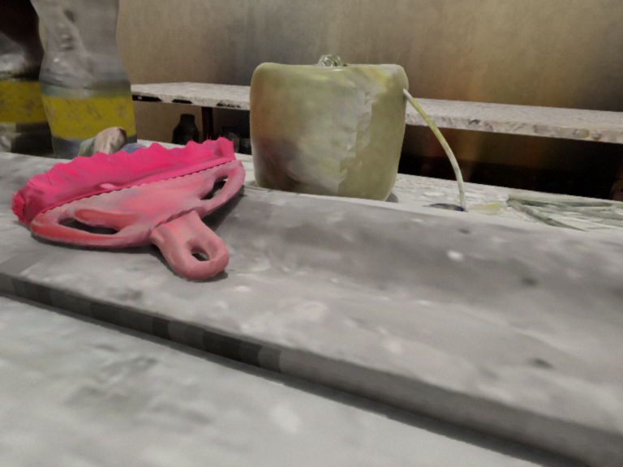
Which one is less deep in the scene, the spot at pixel (88, 280) or the spot at pixel (521, 440)?
the spot at pixel (521, 440)
Could you figure out which of the spot at pixel (160, 328) and the spot at pixel (455, 275) is farther away?
the spot at pixel (455, 275)
Based on this photo, what's the distance between the spot at pixel (521, 440) and the spot at pixel (598, 449)?
24 millimeters
How far off is the spot at pixel (598, 449) from whoever took this picture?
136 millimeters
More than 480 millimeters between the camera and the spot at pixel (518, 223)? Reply YES or NO.
NO
